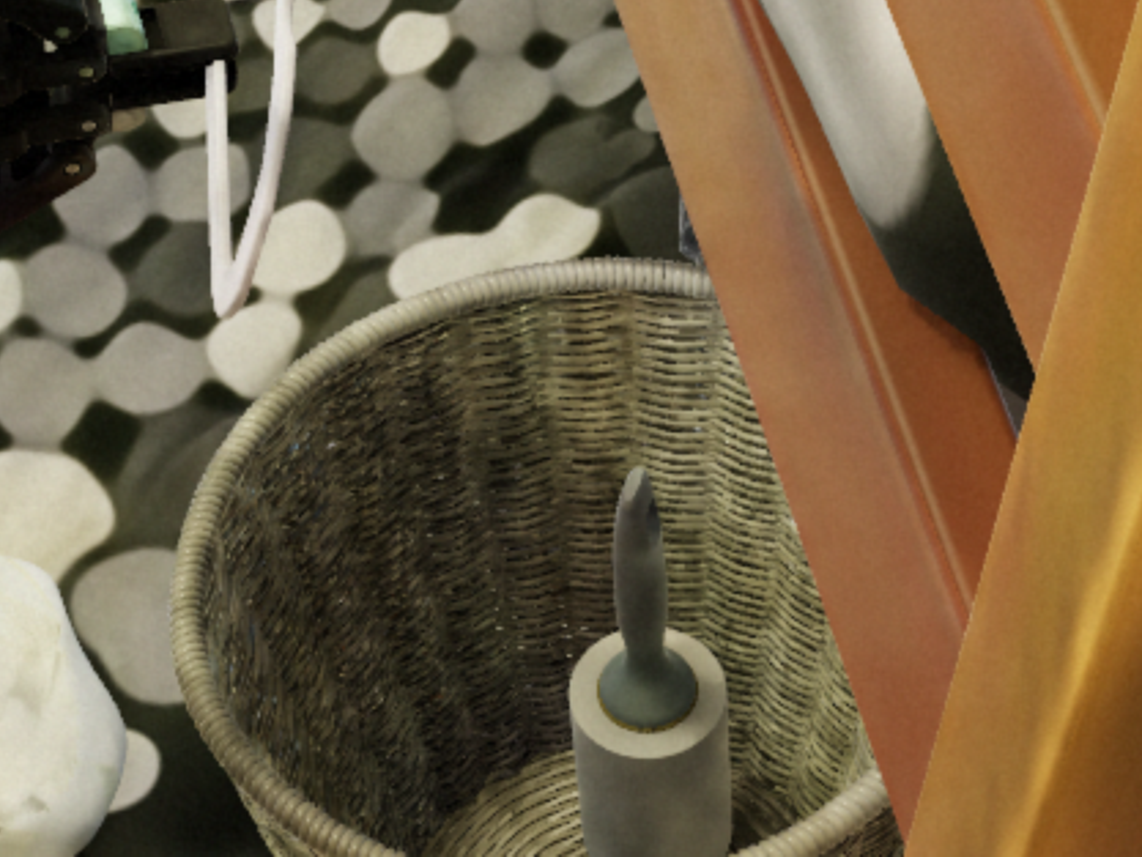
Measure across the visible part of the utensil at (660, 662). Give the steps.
Physical size ≈ 5.6 cm
Edges: (575, 666), (717, 661)
Size in the image = sqrt((717 - 575)^2 + (666 - 661)^2) = 142 px
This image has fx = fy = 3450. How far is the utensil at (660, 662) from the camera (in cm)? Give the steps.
Depth = focal length * physical size / size in the image = 3450 * 5.6 / 142 = 136.1 cm
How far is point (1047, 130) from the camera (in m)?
0.562
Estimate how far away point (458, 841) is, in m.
1.425
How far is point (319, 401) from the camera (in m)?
1.275
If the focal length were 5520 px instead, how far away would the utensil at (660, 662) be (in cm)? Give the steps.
Depth = focal length * physical size / size in the image = 5520 * 5.6 / 142 = 217.7 cm
